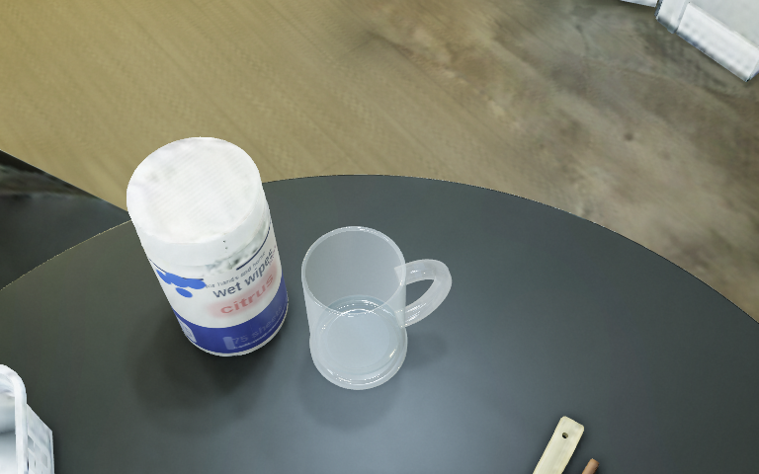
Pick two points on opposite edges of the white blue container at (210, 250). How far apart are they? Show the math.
True span: about 10.5 cm
Opposite edges: (154, 270), (271, 222)
Apparent span = sqrt((271 - 154)^2 + (270 - 222)^2) = 126 px
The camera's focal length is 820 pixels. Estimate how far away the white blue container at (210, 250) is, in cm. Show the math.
Depth = focal length * true span / apparent span = 820 * 10.5 / 126 = 68.3 cm
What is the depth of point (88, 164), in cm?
188.0
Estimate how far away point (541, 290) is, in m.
0.833
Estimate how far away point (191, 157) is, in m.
0.667
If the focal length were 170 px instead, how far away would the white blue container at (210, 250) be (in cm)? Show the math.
Depth = focal length * true span / apparent span = 170 * 10.5 / 126 = 14.2 cm
